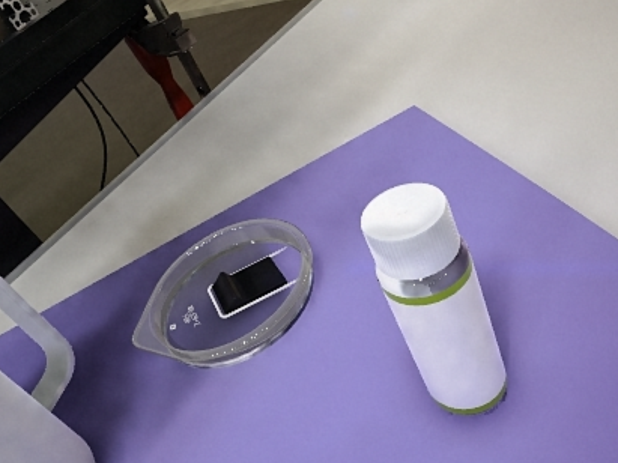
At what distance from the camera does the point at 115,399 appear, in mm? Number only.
243
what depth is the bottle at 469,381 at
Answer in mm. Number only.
163
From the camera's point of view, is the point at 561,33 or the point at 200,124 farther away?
point at 200,124
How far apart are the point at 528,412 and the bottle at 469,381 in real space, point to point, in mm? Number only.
25
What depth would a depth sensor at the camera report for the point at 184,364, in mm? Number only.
243
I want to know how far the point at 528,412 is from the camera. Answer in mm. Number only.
173
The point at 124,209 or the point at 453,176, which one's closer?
point at 453,176
